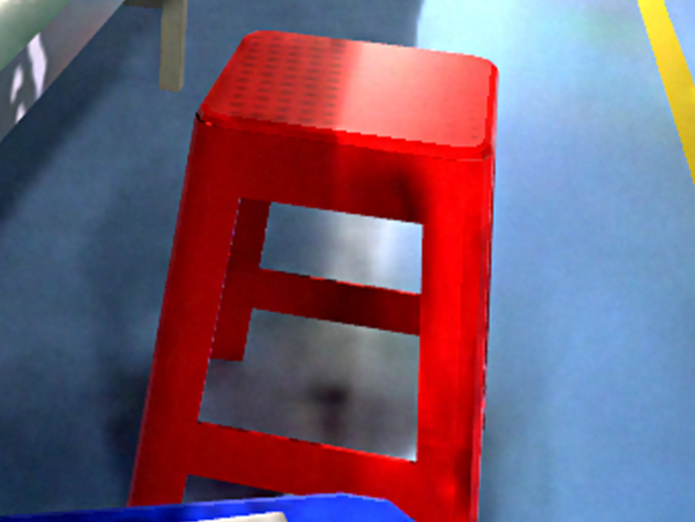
**Which would the camera see as farther away: the point at (5, 70) or the red stool at (294, 129)?
a. the point at (5, 70)
b. the red stool at (294, 129)**
b.

**What's the distance from my viewpoint to the point at (408, 219)?
a. 0.6 m
b. 0.8 m
c. 0.4 m
d. 1.2 m**
d.

**Estimate, in the real 3D scene, the distance from the red stool at (294, 129) to the point at (339, 451).
a. 0.3 m
b. 0.2 m**
a.

**The point at (300, 39) to the point at (420, 490), how far?
a. 0.5 m
b. 0.8 m
c. 0.2 m
d. 0.3 m**
a.

**What's the distance from my viewpoint to the point at (300, 39)?
a. 4.4 m
b. 2.5 m
c. 0.8 m
d. 1.4 m**
d.

**Work out how far the point at (461, 133) is from the camera's viewpoint.
a. 1.2 m
b. 2.1 m
c. 3.6 m**
a.

**Along the viewing direction, how far away is the point at (339, 451)?
a. 4.6 m
b. 1.3 m
c. 2.5 m
d. 8.6 m**
b.

**Using depth, how far is the point at (408, 219) from the point at (461, 133) (m)? A rough figure will do.**
0.1 m

